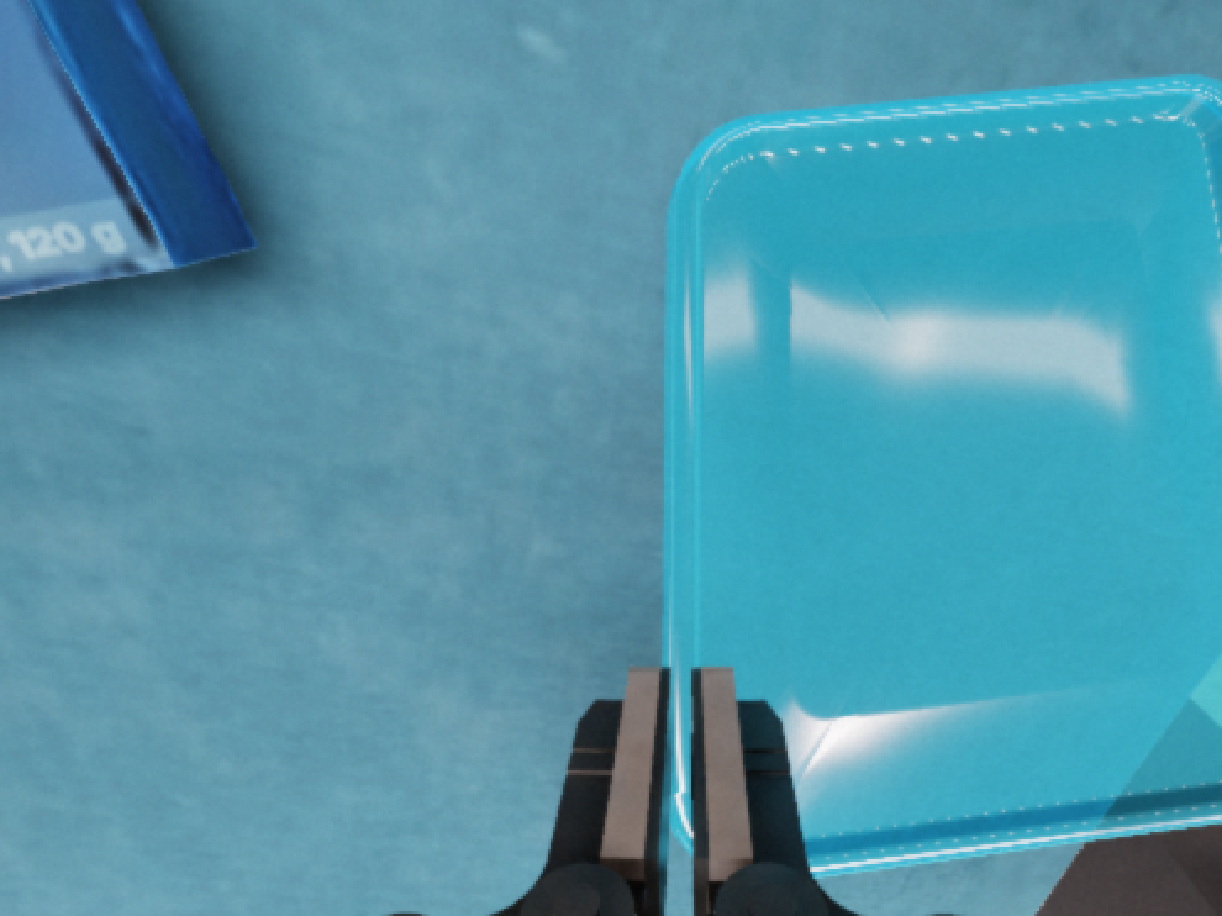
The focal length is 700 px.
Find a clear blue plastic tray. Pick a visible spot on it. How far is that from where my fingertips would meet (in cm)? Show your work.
Where the fingertips would meet: at (680, 741), depth ≈ 11.1 cm
Clear blue plastic tray: at (1060, 366), depth ≈ 12.9 cm
Ahead = object depth − fingertip depth = 12.9 − 11.1 = 1.8 cm
Right of the fingertips ≈ 7.0 cm
Down from the fingertips ≈ -6.4 cm
Distance = √(ahead² + right² + down²) = √(1.8² + 7.0² + (-6.4)²) = 9.7 cm
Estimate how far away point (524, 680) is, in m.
0.210
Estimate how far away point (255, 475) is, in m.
0.175
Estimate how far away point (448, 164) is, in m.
0.145
